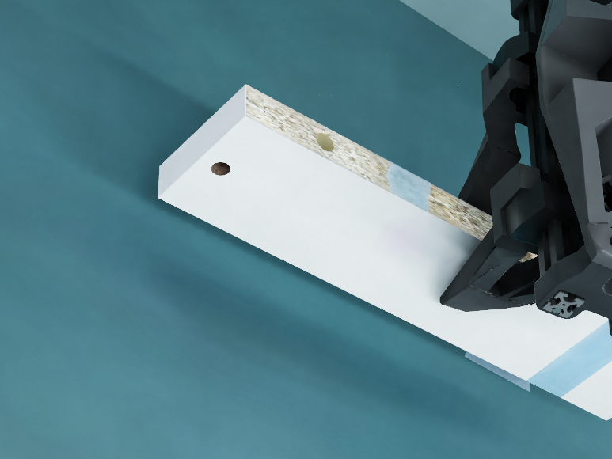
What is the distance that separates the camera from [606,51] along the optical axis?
2.597 feet

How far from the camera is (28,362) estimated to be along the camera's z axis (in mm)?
781

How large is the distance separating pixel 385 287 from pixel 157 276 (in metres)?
0.085

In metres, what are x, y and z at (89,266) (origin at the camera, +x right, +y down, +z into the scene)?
(-0.078, 0.013, 0.824)

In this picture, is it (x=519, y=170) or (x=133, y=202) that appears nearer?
(x=519, y=170)

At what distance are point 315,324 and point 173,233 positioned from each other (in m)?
0.068

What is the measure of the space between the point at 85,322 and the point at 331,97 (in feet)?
0.667

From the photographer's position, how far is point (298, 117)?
0.804 meters

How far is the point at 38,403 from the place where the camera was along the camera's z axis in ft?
2.538

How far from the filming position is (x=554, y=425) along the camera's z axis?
94.4 centimetres

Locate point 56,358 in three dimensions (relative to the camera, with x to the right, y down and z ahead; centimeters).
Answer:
(-8.6, 4.5, 79.0)

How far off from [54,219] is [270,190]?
0.262 ft

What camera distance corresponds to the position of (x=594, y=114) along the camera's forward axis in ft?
2.478

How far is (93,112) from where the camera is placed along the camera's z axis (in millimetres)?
869

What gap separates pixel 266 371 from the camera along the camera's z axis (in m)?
0.852

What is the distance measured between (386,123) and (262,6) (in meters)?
0.073

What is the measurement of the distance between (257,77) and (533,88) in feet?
0.534

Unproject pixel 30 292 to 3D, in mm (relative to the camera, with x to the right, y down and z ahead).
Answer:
(-96, 22, 799)

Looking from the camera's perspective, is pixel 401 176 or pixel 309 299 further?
pixel 309 299

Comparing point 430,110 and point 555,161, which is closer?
point 555,161

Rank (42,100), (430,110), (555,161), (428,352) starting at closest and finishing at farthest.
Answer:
(555,161) < (42,100) < (428,352) < (430,110)

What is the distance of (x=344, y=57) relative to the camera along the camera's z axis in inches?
38.92

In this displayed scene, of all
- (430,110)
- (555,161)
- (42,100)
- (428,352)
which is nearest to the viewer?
(555,161)
